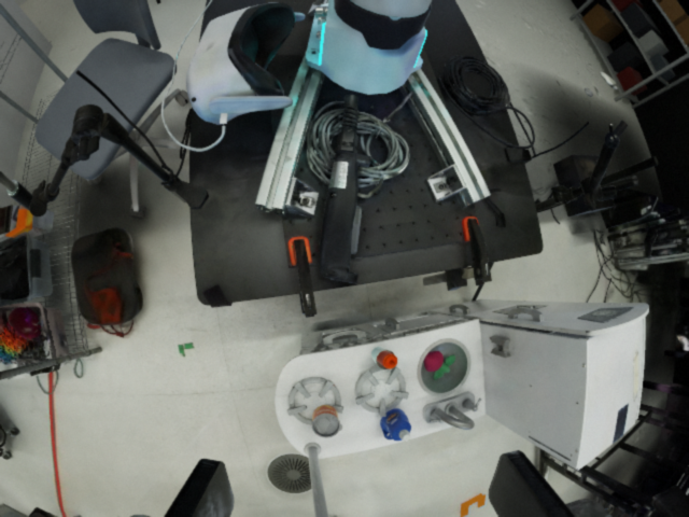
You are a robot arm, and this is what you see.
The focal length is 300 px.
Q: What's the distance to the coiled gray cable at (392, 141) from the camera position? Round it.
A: 0.42 m
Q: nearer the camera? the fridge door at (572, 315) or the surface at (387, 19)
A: The surface at (387, 19)
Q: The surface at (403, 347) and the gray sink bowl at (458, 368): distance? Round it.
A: 0.20 m
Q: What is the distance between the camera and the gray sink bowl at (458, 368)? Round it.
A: 0.79 m
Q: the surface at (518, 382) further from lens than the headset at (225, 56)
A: Yes
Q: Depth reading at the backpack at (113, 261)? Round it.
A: 0.92 m
